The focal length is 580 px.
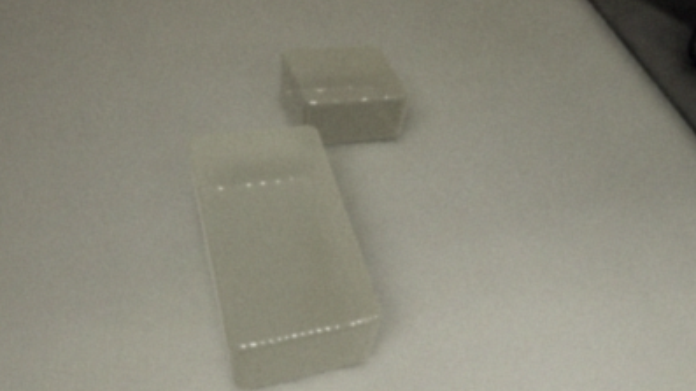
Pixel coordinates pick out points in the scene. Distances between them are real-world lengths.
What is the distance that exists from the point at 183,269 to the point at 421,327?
0.065 meters

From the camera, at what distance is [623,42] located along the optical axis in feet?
0.849

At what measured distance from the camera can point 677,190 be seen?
201mm

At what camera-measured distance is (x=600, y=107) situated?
0.745 feet

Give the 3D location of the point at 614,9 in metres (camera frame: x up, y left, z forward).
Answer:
(0.087, -0.127, 0.272)

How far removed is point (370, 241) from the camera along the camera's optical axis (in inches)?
6.72

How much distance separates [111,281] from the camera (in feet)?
0.504

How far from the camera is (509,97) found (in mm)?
224

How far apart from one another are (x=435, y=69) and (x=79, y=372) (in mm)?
159

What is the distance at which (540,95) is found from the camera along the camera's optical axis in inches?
8.94

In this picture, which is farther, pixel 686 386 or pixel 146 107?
pixel 146 107

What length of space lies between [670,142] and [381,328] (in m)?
0.147

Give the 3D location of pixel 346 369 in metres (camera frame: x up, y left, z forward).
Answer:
(-0.044, 0.000, 0.143)

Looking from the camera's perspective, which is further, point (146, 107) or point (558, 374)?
point (146, 107)

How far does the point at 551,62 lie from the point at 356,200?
0.389 feet

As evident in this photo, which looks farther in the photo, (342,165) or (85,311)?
(342,165)

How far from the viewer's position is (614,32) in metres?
0.264
